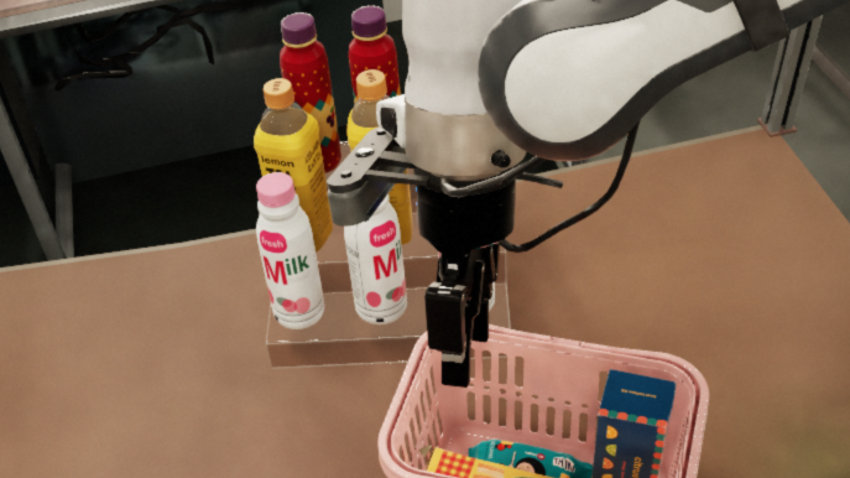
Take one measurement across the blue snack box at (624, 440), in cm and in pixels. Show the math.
Physical span ≈ 6.0 cm
Opposite edges: (596, 435), (664, 448)
Span in the image = sqrt((664 - 596)^2 + (448 - 435)^2) = 69 px
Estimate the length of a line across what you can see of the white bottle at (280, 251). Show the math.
Physical span ≈ 6.0 cm
Opposite edges: (261, 256), (314, 245)
Span in the image = sqrt((314 - 261)^2 + (256 - 245)^2) = 54 px
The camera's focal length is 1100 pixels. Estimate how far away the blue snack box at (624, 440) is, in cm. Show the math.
Distance = focal length * physical span / span in the image = 1100 * 6.0 / 69 = 95.7 cm
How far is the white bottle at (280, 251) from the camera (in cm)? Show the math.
Distance = focal length * physical span / span in the image = 1100 * 6.0 / 54 = 122.2 cm
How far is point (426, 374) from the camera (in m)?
1.09
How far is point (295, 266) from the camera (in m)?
1.21
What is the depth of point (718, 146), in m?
1.49
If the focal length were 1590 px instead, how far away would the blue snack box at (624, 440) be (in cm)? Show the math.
Distance = focal length * physical span / span in the image = 1590 * 6.0 / 69 = 138.3 cm
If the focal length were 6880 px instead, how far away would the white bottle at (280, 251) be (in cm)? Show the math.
Distance = focal length * physical span / span in the image = 6880 * 6.0 / 54 = 764.4 cm
